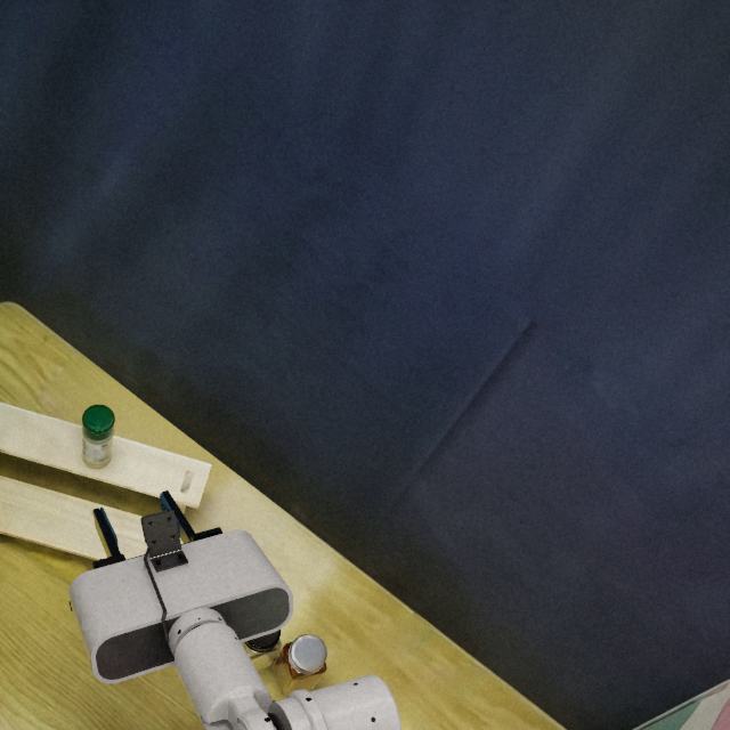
the green capped spice bottle located at (x=99, y=456) depth estimate: 120.8 centimeters.
straight-line distance the surface at (x=294, y=721) to the surface at (x=124, y=532): 61.8 centimeters.
true distance the green capped spice bottle located at (x=99, y=456) to the surface at (x=82, y=518): 10.6 centimeters.
deeper of the surface at (x=124, y=532) and the surface at (x=256, y=634): The surface at (x=124, y=532).
farther item, the surface at (x=276, y=729) vs the surface at (x=180, y=469): The surface at (x=180, y=469).
the surface at (x=82, y=518) distance to camera: 126.8 centimeters.
